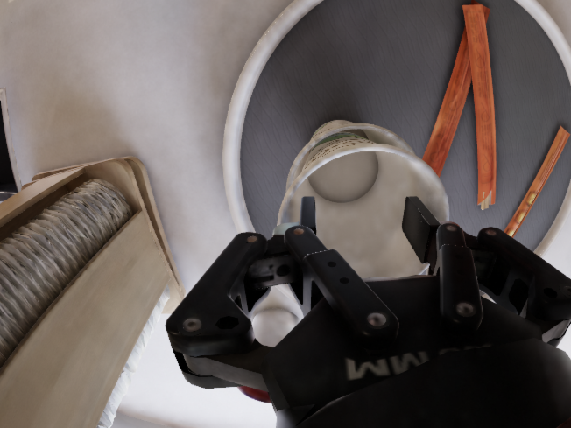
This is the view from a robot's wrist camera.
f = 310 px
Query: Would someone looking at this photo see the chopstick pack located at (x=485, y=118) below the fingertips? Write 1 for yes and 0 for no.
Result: 0.
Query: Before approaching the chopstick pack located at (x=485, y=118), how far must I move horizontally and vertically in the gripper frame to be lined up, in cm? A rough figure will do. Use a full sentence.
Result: The alignment correction needed for the chopstick pack located at (x=485, y=118) in the tool frame is 16 cm right and 4 cm up.
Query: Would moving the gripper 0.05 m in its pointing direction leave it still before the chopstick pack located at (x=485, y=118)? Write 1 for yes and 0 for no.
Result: 1
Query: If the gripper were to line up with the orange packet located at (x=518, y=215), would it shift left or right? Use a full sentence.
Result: Relative to the gripper, the orange packet located at (x=518, y=215) is on the right.
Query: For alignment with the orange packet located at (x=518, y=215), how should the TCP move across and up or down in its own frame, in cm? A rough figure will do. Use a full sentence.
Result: The alignment correction needed for the orange packet located at (x=518, y=215) in the gripper's own frame is 23 cm right and 8 cm down.
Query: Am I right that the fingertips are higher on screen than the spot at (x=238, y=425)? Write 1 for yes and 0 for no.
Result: 1.
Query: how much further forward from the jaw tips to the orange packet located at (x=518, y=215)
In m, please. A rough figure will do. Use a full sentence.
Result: The forward offset of the orange packet located at (x=518, y=215) from the gripper's fingertips along the gripper's axis is 0.13 m.
